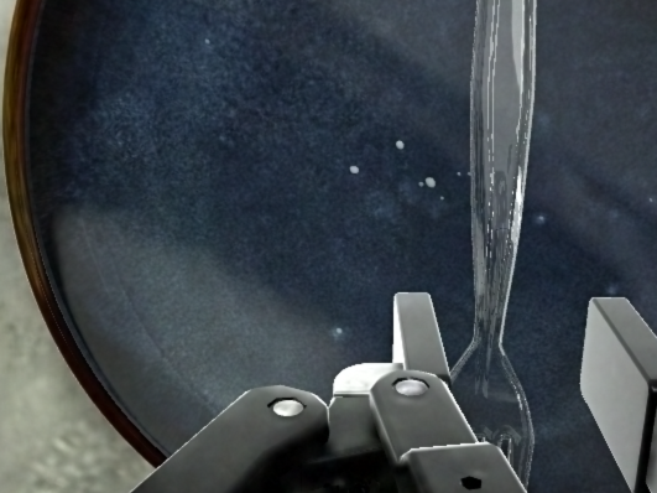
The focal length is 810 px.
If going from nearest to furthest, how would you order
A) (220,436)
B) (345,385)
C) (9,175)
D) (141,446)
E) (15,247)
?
(220,436) < (345,385) < (9,175) < (141,446) < (15,247)

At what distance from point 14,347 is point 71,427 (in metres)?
0.03

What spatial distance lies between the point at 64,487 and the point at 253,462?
164mm

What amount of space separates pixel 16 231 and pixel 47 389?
6.6 centimetres

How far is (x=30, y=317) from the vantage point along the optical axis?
9.08 inches

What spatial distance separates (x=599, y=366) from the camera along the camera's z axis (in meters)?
0.15

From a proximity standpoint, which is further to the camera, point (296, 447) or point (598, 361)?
point (598, 361)

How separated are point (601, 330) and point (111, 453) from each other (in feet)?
0.50

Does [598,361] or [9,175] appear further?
[9,175]

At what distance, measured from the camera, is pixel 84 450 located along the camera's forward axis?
0.788 ft

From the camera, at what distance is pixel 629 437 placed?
0.14 metres

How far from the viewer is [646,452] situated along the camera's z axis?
0.430 feet

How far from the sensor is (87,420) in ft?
0.78

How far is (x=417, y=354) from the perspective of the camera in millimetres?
137

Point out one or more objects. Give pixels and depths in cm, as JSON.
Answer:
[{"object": "fork", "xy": [499, 269], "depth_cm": 18.6}]

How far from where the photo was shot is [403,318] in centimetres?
15.0

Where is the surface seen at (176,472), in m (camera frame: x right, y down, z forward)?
(-0.019, 0.028, 0.101)

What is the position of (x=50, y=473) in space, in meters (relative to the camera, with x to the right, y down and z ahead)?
(-0.083, 0.068, 0.243)
